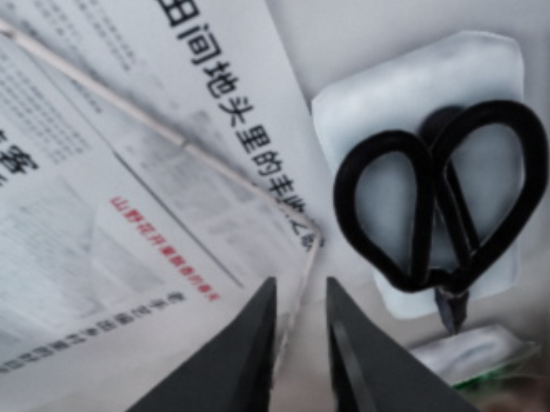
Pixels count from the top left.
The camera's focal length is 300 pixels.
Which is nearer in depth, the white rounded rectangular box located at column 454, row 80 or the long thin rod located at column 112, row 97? the white rounded rectangular box
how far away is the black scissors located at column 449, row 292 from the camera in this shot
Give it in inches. 6.1 in
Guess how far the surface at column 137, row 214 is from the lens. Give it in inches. 6.3 in
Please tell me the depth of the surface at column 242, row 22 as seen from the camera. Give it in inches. 4.0 in
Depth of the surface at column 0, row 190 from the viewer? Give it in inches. 6.0 in
